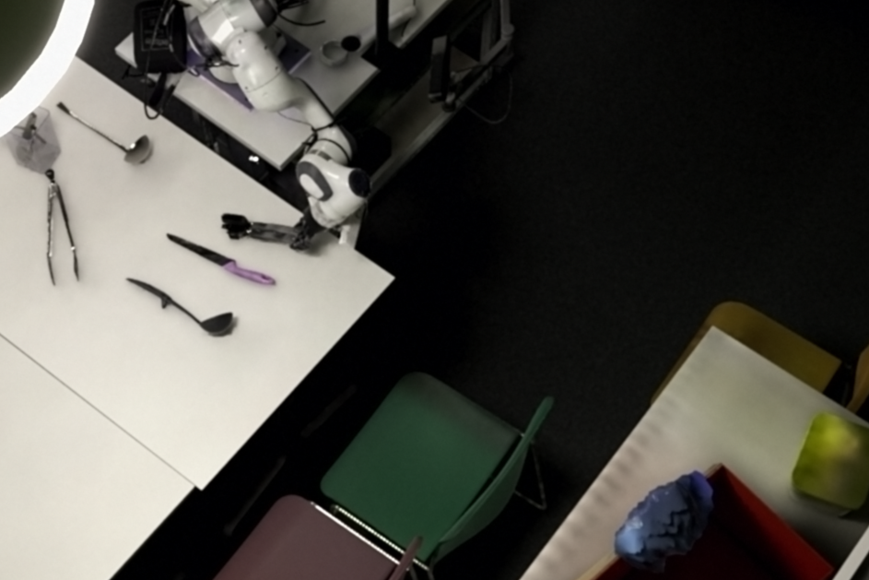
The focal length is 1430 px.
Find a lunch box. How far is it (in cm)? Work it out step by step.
Location: (829, 483)
Edges: (820, 509), (852, 422)
Size in pixels = sqrt((852 - 820)^2 + (509 - 422)^2) = 93 px
Actual size: about 19.2 cm
Distance from the camera = focal length * actual size / size in pixels = 1430 * 19.2 / 93 = 295.2 cm
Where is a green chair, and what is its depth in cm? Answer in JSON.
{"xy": [430, 469], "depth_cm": 379.9}
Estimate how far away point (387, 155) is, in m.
4.566
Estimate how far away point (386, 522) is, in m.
3.726
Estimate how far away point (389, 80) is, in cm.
396.4
